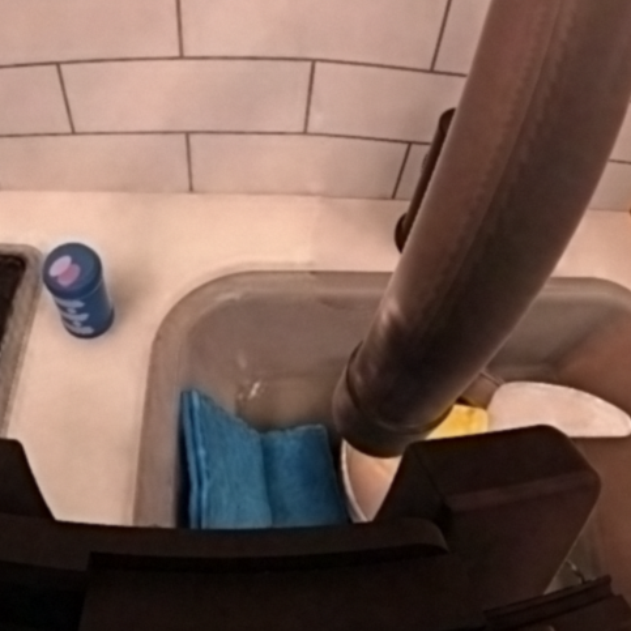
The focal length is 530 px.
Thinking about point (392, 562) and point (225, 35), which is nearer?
point (392, 562)

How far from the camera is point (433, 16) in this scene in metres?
0.172

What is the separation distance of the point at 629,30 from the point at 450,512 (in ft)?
0.173

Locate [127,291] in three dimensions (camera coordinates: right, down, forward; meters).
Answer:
(-0.076, -0.009, 0.207)

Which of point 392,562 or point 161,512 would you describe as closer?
point 392,562

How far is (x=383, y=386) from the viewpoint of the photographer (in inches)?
3.55

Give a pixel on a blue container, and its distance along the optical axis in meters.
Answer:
(82, 275), 0.165 meters

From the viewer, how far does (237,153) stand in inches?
8.74

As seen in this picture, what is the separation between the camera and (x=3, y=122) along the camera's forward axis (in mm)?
190

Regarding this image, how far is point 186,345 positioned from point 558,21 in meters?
0.172

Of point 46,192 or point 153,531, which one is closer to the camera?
point 153,531

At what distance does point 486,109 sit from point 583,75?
0.039 ft

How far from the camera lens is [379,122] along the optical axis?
21.4 cm

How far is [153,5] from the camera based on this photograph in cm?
15.7

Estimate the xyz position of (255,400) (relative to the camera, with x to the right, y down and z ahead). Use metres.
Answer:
(-0.029, 0.042, 0.260)

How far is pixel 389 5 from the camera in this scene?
0.168m

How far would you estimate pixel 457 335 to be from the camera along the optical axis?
0.072m

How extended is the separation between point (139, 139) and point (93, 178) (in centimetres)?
3.5
